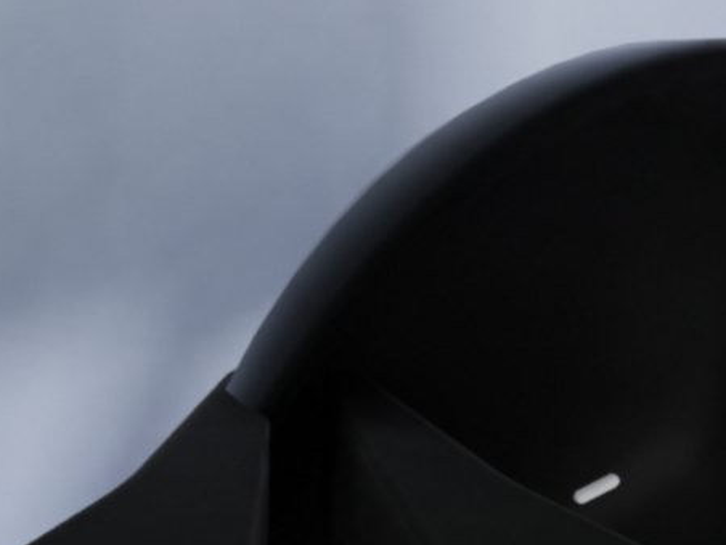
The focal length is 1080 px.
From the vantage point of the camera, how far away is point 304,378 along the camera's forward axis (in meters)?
0.074

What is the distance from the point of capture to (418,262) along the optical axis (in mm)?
96

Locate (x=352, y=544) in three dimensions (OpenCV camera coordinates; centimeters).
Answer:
(-0.1, 1.8, 7.4)

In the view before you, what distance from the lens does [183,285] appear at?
0.164 metres

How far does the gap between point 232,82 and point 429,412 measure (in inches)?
2.67

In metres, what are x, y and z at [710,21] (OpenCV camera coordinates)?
(0.061, -0.045, 0.194)

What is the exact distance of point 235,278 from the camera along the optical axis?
6.64 inches

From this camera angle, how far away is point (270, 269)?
171 mm

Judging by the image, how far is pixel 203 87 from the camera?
15.2 cm

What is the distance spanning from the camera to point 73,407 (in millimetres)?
164

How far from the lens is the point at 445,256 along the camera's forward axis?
0.097 metres

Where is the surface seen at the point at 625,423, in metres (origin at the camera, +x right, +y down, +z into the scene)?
(0.027, 0.015, 0.118)

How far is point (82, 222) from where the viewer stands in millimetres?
152
